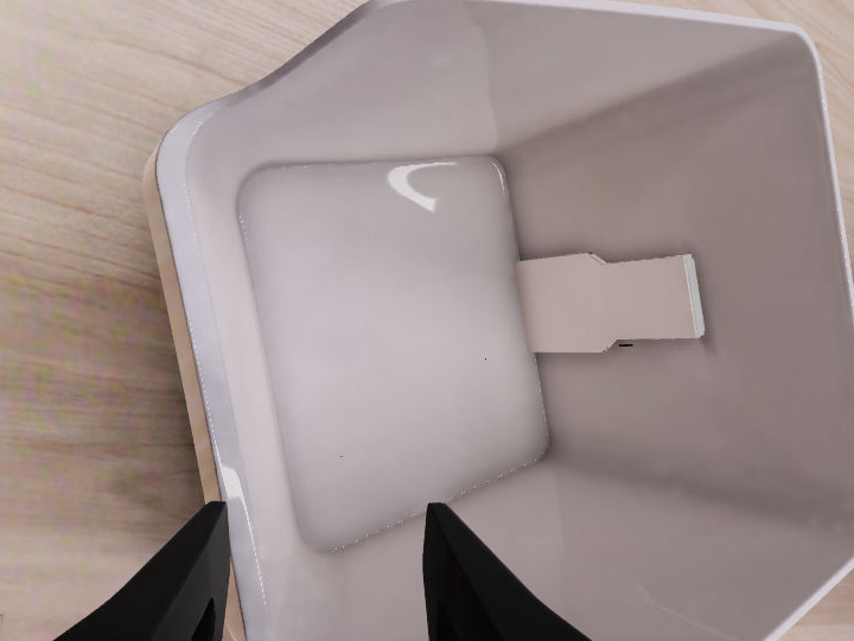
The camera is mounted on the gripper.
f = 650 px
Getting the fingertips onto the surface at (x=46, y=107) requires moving 3.0 inches to the left, 2.2 inches up and 3.9 inches forward.
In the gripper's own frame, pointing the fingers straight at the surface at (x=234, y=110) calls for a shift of 0.8 inches to the left and 2.4 inches up.
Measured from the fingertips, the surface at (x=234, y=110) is 3.4 inches away.
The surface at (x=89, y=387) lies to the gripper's left.
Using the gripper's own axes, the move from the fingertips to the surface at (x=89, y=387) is 2.6 inches to the left, 0.6 inches down and 2.8 inches forward.
